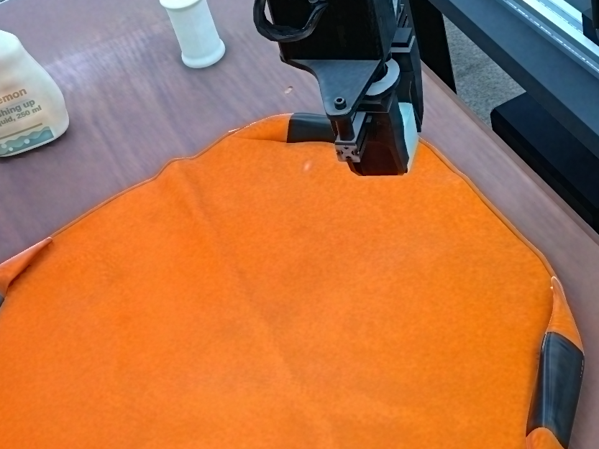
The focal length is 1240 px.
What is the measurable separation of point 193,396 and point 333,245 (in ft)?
0.37

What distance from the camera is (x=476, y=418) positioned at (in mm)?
555

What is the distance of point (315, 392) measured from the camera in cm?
58.4

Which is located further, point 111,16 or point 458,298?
point 111,16

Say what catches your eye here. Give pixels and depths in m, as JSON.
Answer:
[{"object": "white bottle", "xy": [18, 121], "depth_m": 0.751}]

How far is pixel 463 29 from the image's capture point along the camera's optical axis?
34.55 inches

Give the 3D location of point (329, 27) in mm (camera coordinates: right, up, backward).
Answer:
(13, 83, -518)

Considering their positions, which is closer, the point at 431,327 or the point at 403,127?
the point at 403,127

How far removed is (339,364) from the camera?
0.60 meters

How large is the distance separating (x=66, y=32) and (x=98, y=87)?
7.5 centimetres

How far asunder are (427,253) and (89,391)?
18.4cm

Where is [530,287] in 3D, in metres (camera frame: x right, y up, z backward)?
(0.112, -0.031, -0.601)

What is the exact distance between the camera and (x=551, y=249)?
0.62m

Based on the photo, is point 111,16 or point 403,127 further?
point 111,16

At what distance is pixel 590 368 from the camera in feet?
1.85

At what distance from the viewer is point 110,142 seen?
75.9 centimetres

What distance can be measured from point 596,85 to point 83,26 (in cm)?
34.8

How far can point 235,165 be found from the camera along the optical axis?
0.71m
